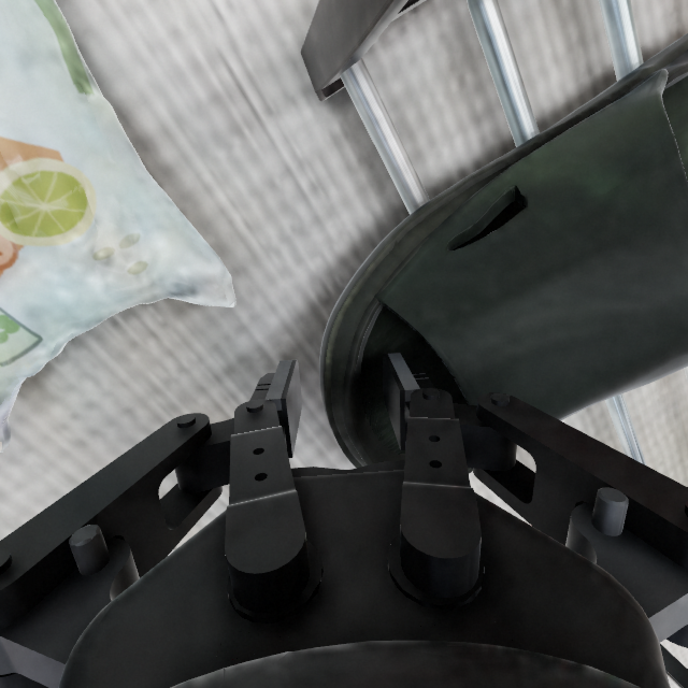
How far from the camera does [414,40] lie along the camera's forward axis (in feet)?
0.526

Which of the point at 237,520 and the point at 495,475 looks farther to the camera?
the point at 495,475

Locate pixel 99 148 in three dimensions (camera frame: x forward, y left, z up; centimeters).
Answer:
(11.7, 7.5, 6.0)

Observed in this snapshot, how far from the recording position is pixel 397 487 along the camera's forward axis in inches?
3.10

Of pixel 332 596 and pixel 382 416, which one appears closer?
pixel 332 596

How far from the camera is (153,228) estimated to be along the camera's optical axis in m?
0.125

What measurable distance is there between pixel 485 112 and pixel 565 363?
0.123 meters

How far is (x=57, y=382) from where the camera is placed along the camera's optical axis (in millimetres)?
162

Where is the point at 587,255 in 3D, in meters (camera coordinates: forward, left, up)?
(0.124, -0.079, 0.029)

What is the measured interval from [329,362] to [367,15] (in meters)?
0.107

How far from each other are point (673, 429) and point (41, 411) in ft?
1.290

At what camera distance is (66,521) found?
0.241ft

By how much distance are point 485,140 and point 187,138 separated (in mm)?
133

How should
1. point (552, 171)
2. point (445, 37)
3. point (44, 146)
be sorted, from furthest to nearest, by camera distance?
point (445, 37)
point (552, 171)
point (44, 146)

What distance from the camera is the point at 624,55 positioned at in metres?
0.163

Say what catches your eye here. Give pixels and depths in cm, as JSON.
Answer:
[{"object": "shoe rack", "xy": [329, 62], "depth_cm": 13.2}]

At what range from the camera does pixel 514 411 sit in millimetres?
103

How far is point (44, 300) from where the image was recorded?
12.1cm
